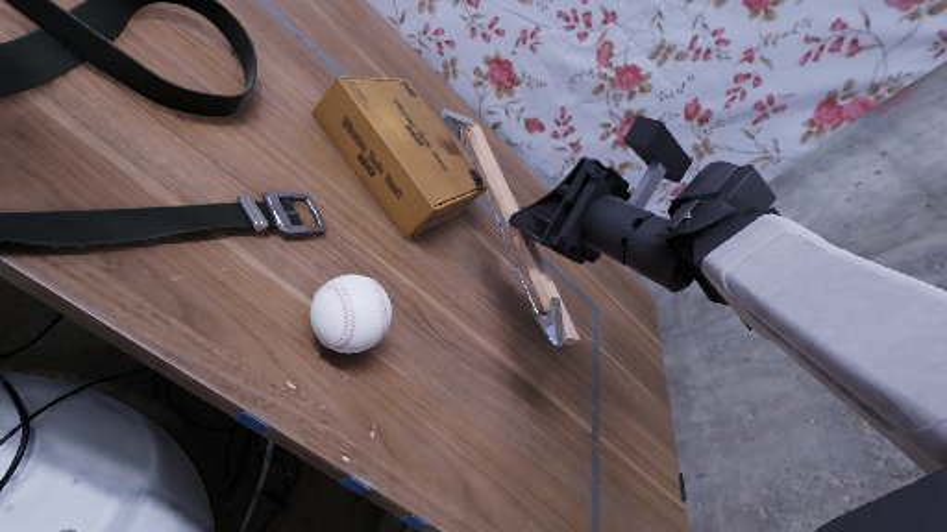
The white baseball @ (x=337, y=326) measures 0.068 meters across.
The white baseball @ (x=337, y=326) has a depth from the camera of 0.342 meters.
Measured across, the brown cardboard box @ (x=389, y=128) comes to 0.215 meters.
